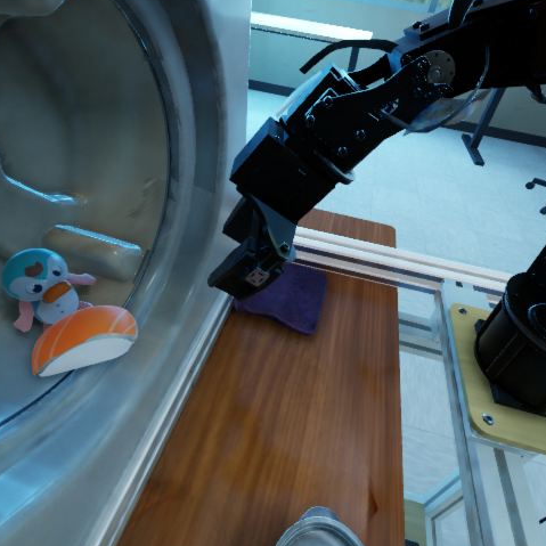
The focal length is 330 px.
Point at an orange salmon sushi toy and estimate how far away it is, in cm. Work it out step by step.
Position in the image: (57, 347)
Edge pixels: (75, 312), (89, 364)
Apparent size = √((89 − 75)² + (364 − 312)²) = 54 px
Physical size ≈ 3.5 cm
Distance from the camera = focal length × physical size / apparent size = 330 × 3.5 / 54 = 21.4 cm
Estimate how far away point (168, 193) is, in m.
0.29
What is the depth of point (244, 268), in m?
0.19
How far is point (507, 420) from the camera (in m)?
0.28
